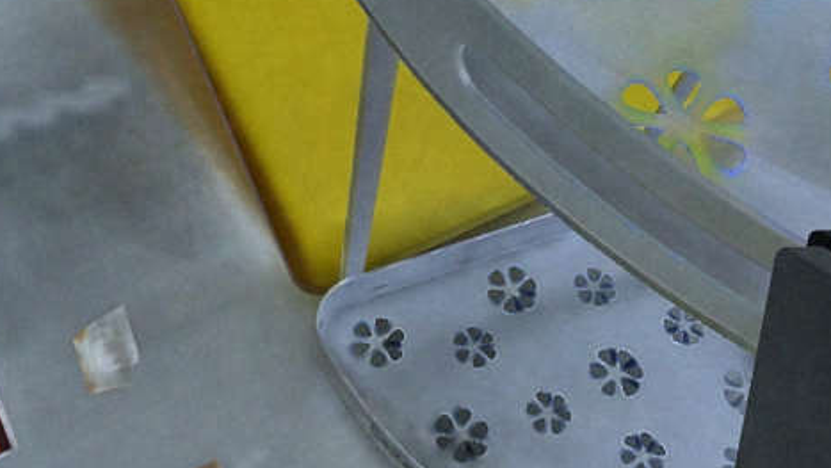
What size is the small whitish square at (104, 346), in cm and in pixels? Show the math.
Real span ~ 4.0 cm
Endpoints: (97, 320), (117, 387)
Apparent span = sqrt((117 - 97)**2 + (387 - 320)**2) = 70 px
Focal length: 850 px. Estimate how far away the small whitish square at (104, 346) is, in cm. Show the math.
Depth = focal length * real span / apparent span = 850 * 4.0 / 70 = 48.6 cm
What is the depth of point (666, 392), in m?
0.44
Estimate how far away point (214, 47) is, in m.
0.48
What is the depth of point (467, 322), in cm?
45.2
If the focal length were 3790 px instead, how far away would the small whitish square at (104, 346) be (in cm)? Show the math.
Depth = focal length * real span / apparent span = 3790 * 4.0 / 70 = 216.6 cm
